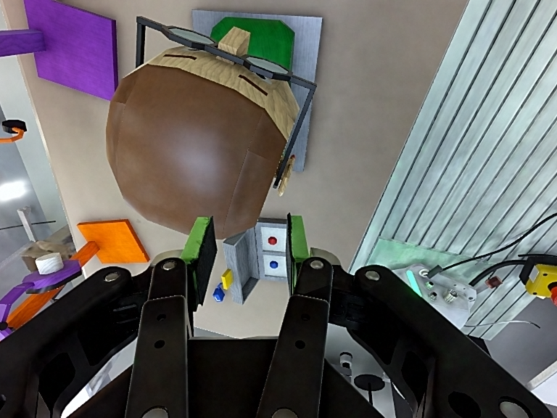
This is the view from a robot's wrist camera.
Query: Find the depth of the neckband at column 21, row 125. Report lengths in centimeters. Answer in a sentence.
Result: I'd estimate 34.5 centimeters.
Query: Find the depth of the headset at column 36, row 281. Report lengths in centimeters. Answer in a sentence.
Result: I'd estimate 44.1 centimeters.
Query: Find the depth of the orange stand at column 109, row 249. Report lengths in centimeters. Answer in a sentence.
Result: I'd estimate 63.0 centimeters.
Query: Find the depth of the spectacles at column 278, row 74. Report lengths in centimeters. Answer in a sentence.
Result: I'd estimate 20.7 centimeters.
Query: Find the depth of the spot at pixel column 510, row 255. Report lengths in centimeters. Answer in a sentence.
Result: I'd estimate 66.1 centimeters.
